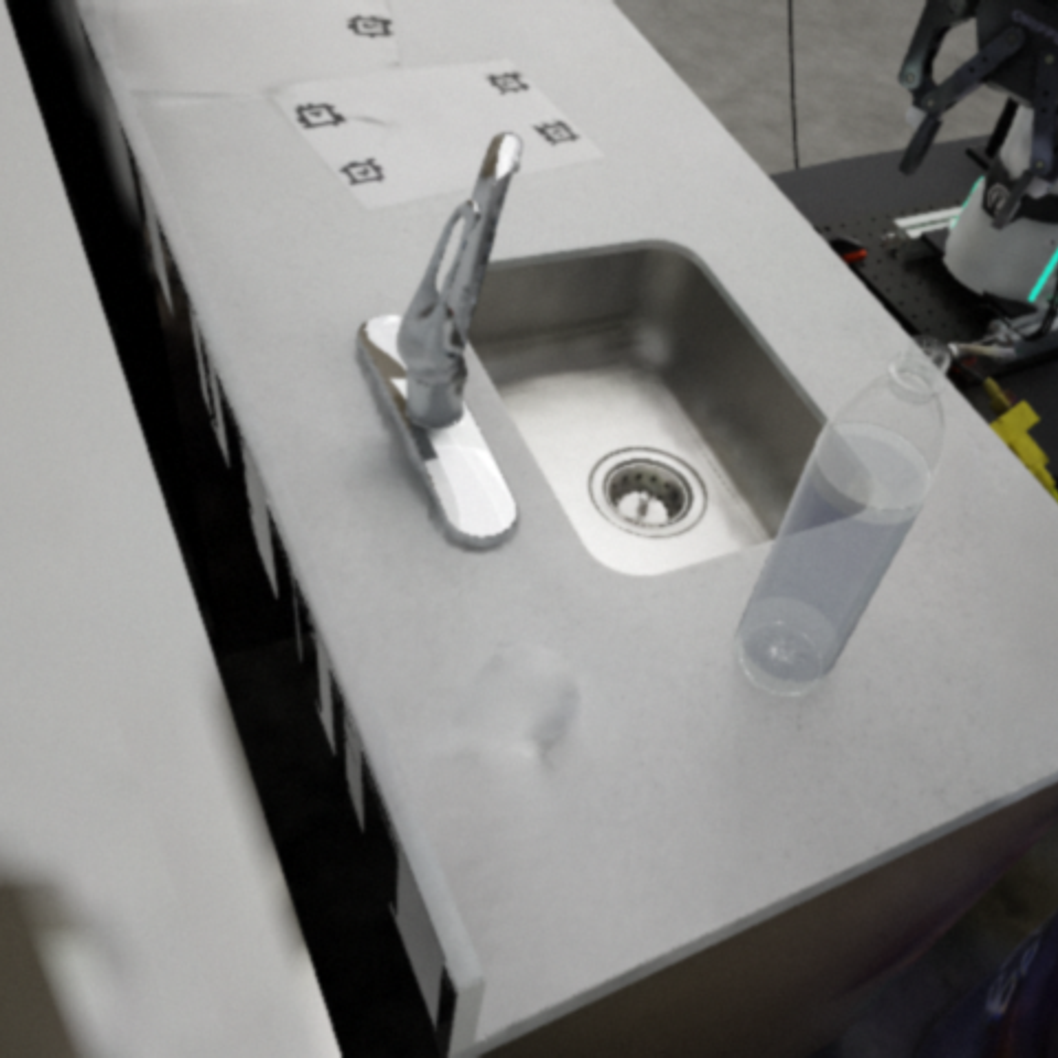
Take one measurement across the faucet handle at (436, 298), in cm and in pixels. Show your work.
Real size ≈ 11.0 cm
Edge pixels: (429, 385), (442, 231)
Size in the image = √((442 − 429)² + (385 − 231)²) = 155 px
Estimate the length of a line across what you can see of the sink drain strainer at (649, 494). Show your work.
Real size ≈ 8.2 cm
Edge pixels: (606, 494), (687, 494)
Size in the image = 687 − 606 = 81 px
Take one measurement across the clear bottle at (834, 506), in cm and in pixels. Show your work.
Real size ≈ 7.1 cm
Edge pixels: (796, 487), (903, 541)
Size in the image = √((903 − 796)² + (541 − 487)²) = 120 px
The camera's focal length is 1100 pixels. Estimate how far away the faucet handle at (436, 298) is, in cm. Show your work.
Depth = focal length × real size ÷ size in the image = 1100 × 11.0 ÷ 155 = 78.1 cm
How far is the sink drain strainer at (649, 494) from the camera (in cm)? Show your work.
Depth = focal length × real size ÷ size in the image = 1100 × 8.2 ÷ 81 = 111.4 cm
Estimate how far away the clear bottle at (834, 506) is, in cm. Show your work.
Depth = focal length × real size ÷ size in the image = 1100 × 7.1 ÷ 120 = 65.1 cm
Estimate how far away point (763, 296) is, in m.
1.073
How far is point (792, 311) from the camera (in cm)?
106.7
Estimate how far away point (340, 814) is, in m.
1.542
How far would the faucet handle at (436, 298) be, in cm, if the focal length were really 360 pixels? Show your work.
Depth = focal length × real size ÷ size in the image = 360 × 11.0 ÷ 155 = 25.5 cm
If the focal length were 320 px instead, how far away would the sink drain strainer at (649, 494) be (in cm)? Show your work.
Depth = focal length × real size ÷ size in the image = 320 × 8.2 ÷ 81 = 32.4 cm
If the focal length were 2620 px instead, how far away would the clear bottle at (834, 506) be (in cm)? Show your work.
Depth = focal length × real size ÷ size in the image = 2620 × 7.1 ÷ 120 = 155.0 cm
